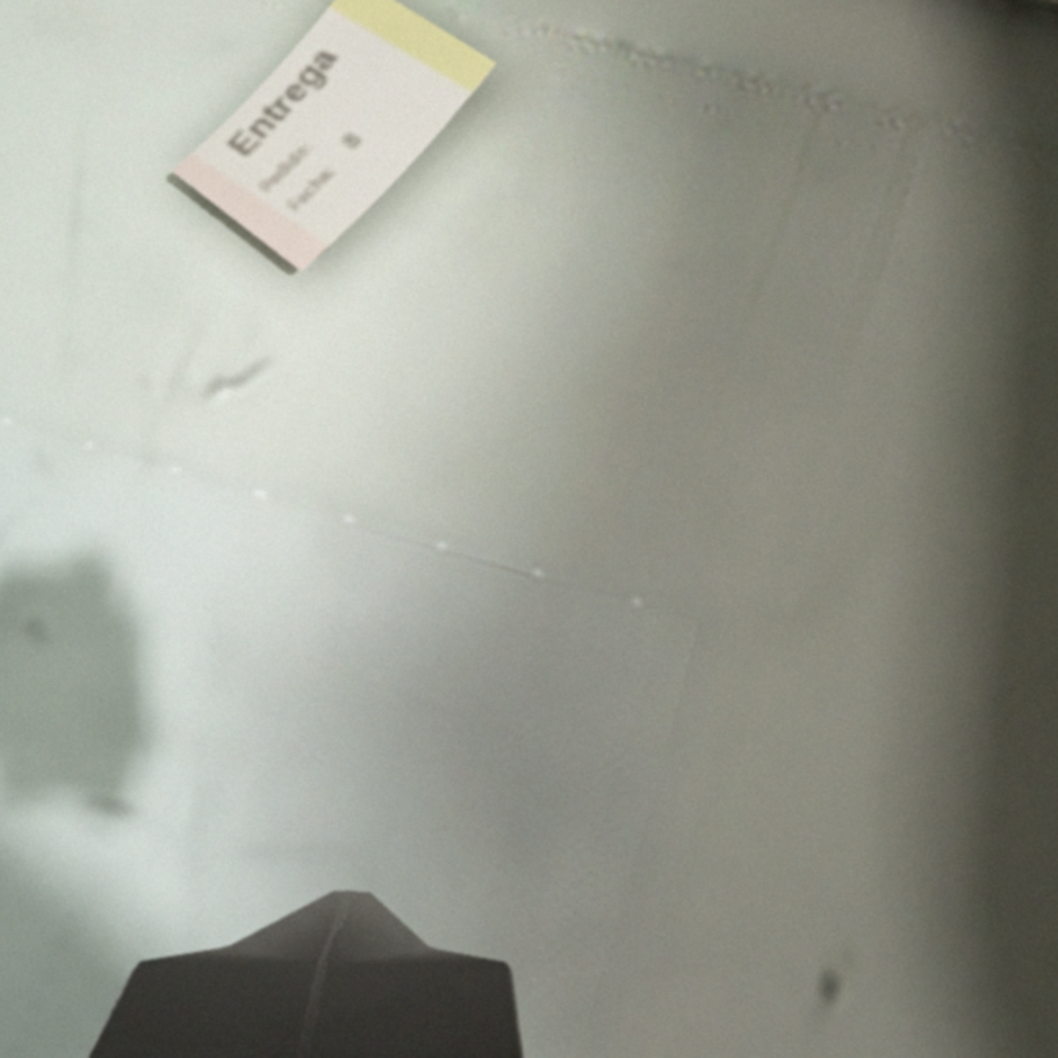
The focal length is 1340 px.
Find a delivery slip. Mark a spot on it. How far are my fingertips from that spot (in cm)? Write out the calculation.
Where the fingertips would meet: at (354, 913), depth ≈ 12.4 cm
Delivery slip: at (304, 166), depth ≈ 26.7 cm
Ahead = object depth - fingertip depth = 26.7 - 12.4 = 14.3 cm
Right of the fingertips ≈ -1.8 cm
Down from the fingertips ≈ -10.0 cm
Distance = sqrt(ahead^2 + right^2 + down^2) = sqrt(14.3^2 + (-1.8)^2 + (-10.0)^2) = 17.5 cm
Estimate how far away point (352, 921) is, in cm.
10.4
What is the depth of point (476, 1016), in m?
0.079
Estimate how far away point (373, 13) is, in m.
0.276
